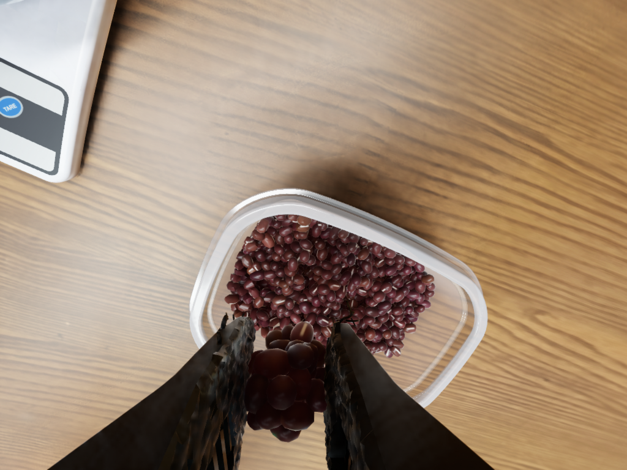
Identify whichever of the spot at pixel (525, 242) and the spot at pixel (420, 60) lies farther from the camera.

The spot at pixel (525, 242)

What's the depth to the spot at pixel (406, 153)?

221 mm

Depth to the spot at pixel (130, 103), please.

204 mm

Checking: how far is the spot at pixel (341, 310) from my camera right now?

220 mm

